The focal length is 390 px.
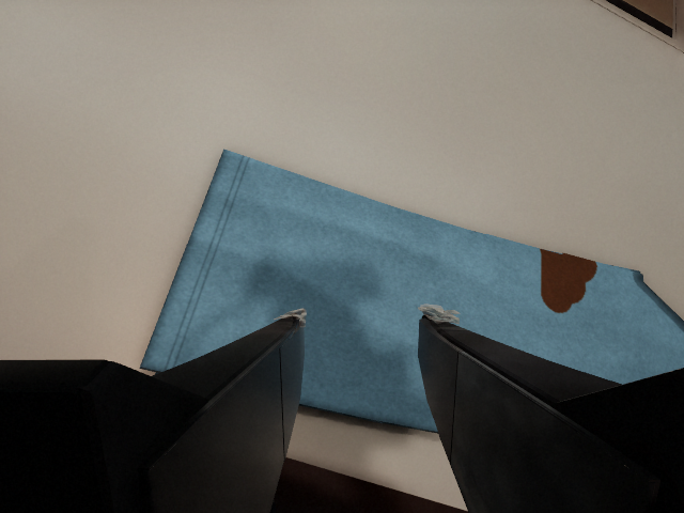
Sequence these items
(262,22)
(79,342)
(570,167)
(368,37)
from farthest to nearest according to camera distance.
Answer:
(570,167) → (368,37) → (262,22) → (79,342)

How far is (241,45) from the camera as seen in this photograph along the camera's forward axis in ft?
1.048

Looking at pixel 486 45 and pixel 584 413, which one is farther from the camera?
pixel 486 45

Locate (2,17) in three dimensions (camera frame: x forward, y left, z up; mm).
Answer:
(275, 238, 167)

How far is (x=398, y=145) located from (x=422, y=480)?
0.841 ft

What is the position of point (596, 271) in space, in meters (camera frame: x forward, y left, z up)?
(0.344, -0.223, -0.014)

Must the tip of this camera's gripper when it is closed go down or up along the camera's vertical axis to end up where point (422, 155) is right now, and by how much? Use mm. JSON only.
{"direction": "up", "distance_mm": 109}

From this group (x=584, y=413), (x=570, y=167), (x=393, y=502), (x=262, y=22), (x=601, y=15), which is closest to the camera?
(x=584, y=413)

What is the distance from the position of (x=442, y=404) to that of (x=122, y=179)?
10.43 inches

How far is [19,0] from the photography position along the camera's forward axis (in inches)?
11.08

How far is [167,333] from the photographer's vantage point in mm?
243

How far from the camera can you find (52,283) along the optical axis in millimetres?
242

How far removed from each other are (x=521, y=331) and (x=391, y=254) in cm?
12.0

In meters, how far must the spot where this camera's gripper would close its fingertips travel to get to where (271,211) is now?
0.187

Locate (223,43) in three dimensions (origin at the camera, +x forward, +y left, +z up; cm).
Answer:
(31.6, 9.5, 17.2)

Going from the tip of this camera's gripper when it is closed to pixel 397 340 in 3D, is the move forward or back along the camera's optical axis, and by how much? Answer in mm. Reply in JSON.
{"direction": "forward", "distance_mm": 170}

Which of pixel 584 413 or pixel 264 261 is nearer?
pixel 584 413

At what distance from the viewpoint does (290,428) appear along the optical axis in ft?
0.287

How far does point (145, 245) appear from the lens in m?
0.261

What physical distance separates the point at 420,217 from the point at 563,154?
182 mm

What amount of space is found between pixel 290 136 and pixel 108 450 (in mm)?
299

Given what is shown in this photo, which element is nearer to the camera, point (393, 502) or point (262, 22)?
point (262, 22)

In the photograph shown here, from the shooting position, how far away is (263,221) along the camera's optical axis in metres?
0.277

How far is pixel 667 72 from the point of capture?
46.0 centimetres

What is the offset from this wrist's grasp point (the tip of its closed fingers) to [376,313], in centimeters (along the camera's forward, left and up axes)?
(17.1, -1.9, -1.9)

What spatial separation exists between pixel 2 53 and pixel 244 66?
0.529 ft

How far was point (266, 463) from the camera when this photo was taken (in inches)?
2.86
